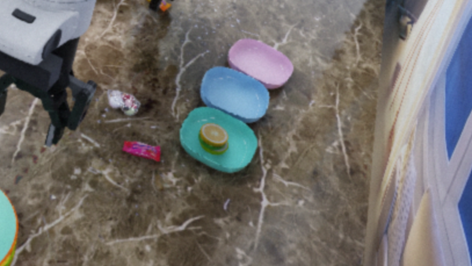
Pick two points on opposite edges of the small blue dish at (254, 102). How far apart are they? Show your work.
Actual span ≈ 13.3 cm
Edges: (202, 80), (266, 108)
Span in pixels = √((266 − 202)² + (108 − 80)²) = 70 px
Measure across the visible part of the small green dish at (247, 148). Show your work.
Actual span ≈ 13.4 cm
Edges: (183, 122), (252, 157)
Span in pixels = √((252 − 183)² + (157 − 122)²) = 77 px
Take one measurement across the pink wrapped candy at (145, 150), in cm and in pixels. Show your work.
Actual span ≈ 6.1 cm
Edges: (124, 145), (159, 154)
Span in pixels = √((159 − 124)² + (154 − 145)²) = 36 px
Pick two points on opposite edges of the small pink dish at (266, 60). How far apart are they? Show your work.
Actual span ≈ 13.4 cm
Edges: (232, 47), (288, 78)
Span in pixels = √((288 − 232)² + (78 − 47)²) = 64 px
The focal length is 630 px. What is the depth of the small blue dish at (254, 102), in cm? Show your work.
Distance from the camera = focal length × actual span ÷ span in pixels = 630 × 13.3 ÷ 70 = 119.7 cm
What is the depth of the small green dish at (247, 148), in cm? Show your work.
Distance from the camera = focal length × actual span ÷ span in pixels = 630 × 13.4 ÷ 77 = 109.6 cm
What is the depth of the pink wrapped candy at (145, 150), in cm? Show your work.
Distance from the camera = focal length × actual span ÷ span in pixels = 630 × 6.1 ÷ 36 = 106.8 cm
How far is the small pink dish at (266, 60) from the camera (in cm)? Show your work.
Distance from the camera = focal length × actual span ÷ span in pixels = 630 × 13.4 ÷ 64 = 131.9 cm
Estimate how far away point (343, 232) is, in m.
1.045
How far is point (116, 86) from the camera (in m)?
1.162
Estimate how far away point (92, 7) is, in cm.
62.6
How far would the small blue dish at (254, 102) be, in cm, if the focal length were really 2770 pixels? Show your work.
Distance from the camera = focal length × actual span ÷ span in pixels = 2770 × 13.3 ÷ 70 = 526.3 cm
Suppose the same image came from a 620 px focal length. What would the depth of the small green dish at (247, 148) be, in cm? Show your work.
Distance from the camera = focal length × actual span ÷ span in pixels = 620 × 13.4 ÷ 77 = 107.9 cm
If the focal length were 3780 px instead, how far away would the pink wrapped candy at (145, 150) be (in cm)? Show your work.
Distance from the camera = focal length × actual span ÷ span in pixels = 3780 × 6.1 ÷ 36 = 640.5 cm
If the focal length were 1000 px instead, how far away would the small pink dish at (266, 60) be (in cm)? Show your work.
Distance from the camera = focal length × actual span ÷ span in pixels = 1000 × 13.4 ÷ 64 = 209.4 cm
